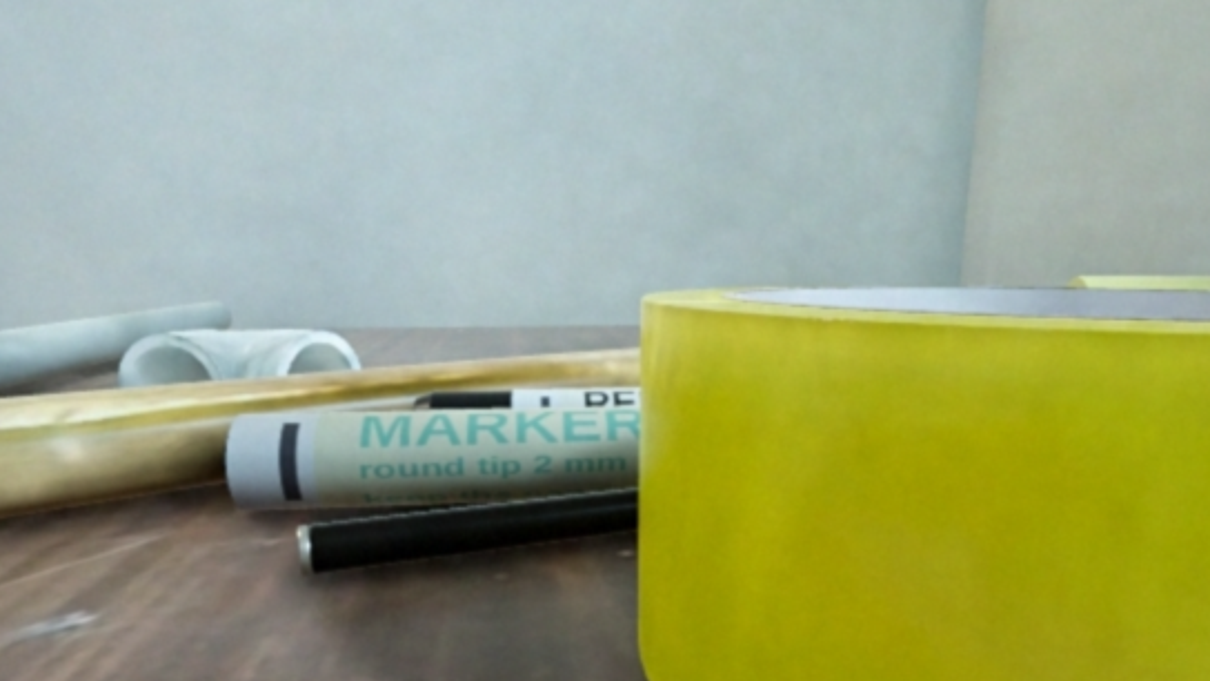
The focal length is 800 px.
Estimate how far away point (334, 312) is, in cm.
66.3
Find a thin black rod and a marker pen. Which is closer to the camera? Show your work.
Thin black rod: pixel (523, 519), depth ≈ 13.7 cm
Marker pen: pixel (599, 457), depth ≈ 16.0 cm
Compare the depths: 13.7 < 16.0
Answer: thin black rod
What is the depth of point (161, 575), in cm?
12.9
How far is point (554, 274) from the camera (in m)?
0.689
